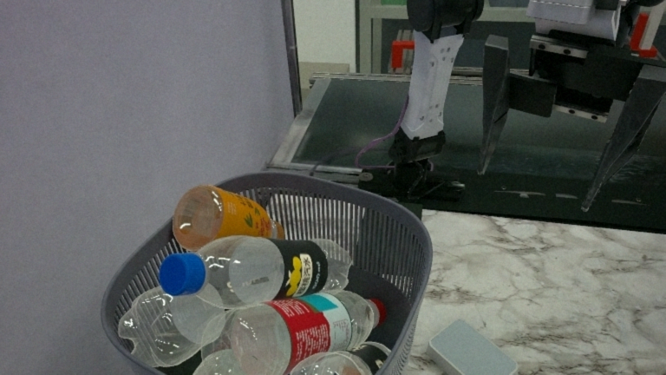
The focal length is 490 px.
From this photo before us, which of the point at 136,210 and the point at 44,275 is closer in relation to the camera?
the point at 44,275

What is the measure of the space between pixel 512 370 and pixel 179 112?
1.838 ft

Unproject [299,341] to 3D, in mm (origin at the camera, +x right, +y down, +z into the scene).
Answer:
(-27, 123, 395)

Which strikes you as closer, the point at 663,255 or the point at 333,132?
the point at 663,255

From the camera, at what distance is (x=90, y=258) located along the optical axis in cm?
52.2

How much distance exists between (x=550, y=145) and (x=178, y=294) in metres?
0.961

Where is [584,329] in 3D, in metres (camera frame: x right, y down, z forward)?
(0.360, 0.203, 0.709)

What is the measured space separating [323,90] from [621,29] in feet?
3.175

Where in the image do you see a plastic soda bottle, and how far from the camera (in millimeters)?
(305, 266), 450 millimeters

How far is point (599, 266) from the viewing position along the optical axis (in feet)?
2.639

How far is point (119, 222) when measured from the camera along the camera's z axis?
1.855ft

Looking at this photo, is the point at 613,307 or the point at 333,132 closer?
the point at 613,307

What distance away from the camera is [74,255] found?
497mm

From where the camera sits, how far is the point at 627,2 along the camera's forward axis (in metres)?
0.350

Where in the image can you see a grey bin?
(404, 316)

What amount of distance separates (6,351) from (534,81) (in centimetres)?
51.9

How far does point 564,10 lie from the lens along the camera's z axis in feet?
1.145

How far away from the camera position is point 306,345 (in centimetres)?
40.2

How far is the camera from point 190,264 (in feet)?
1.137
